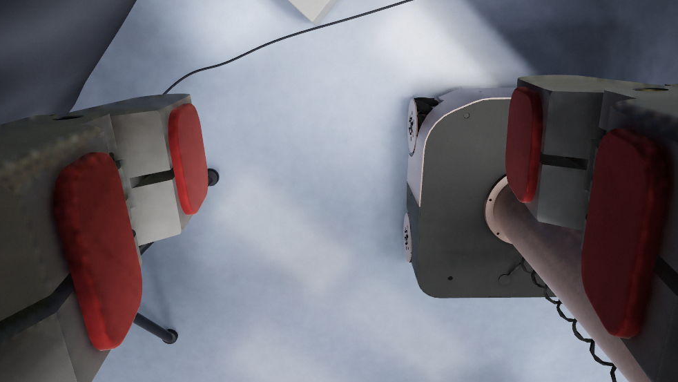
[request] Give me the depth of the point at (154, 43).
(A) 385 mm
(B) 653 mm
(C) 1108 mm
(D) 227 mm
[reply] C
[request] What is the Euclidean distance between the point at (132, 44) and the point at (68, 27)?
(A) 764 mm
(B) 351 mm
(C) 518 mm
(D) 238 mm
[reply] B
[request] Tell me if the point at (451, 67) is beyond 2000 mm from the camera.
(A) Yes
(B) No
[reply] B
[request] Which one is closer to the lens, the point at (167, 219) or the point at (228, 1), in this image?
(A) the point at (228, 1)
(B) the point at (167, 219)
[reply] B
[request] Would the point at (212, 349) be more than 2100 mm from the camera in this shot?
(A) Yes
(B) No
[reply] B
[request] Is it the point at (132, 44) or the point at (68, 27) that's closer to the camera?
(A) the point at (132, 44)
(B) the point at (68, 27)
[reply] B
